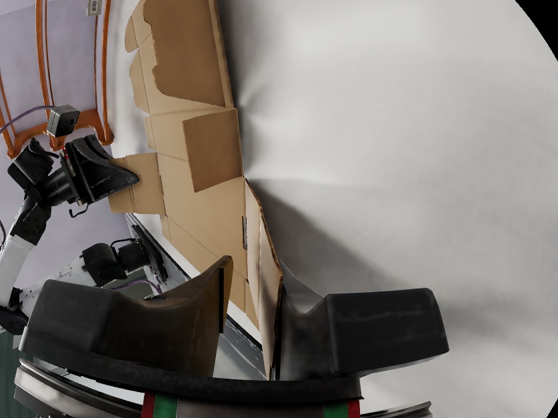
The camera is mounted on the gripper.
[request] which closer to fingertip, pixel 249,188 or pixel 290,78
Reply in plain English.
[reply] The answer is pixel 249,188.
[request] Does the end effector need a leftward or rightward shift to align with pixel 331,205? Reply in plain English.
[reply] Should be right.
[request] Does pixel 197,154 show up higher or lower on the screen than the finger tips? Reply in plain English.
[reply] Pixel 197,154 is higher in the 2D image.
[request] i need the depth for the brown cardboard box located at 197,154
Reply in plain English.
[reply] Roughly 13.4 centimetres from the viewpoint.
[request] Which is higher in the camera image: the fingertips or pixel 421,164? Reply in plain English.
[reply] Pixel 421,164 is higher in the camera image.
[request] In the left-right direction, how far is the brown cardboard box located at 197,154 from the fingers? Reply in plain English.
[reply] About 3.3 centimetres left, I think.
